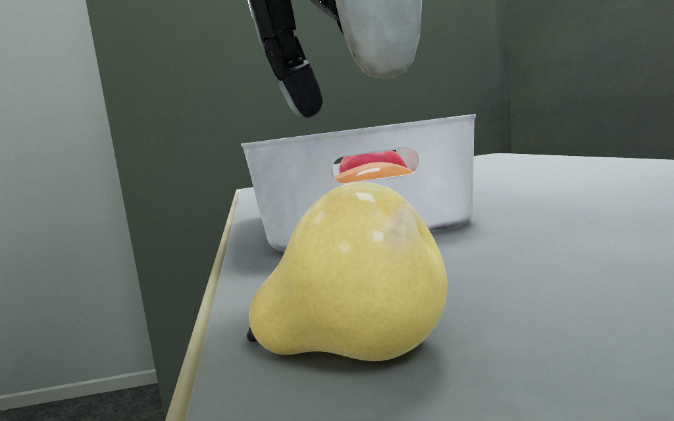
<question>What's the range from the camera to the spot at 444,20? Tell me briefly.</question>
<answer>Maybe 147.6 centimeters.</answer>
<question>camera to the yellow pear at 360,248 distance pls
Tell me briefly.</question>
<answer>I'd estimate 17.4 centimeters.</answer>
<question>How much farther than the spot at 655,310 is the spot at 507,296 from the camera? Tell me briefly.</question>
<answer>Depth difference is 3.9 centimeters.</answer>
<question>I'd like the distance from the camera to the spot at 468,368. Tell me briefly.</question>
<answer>Somewhere near 19.2 centimeters.</answer>
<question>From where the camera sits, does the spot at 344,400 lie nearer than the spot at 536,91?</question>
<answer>Yes.</answer>
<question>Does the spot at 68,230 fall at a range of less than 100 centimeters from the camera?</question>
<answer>No.</answer>
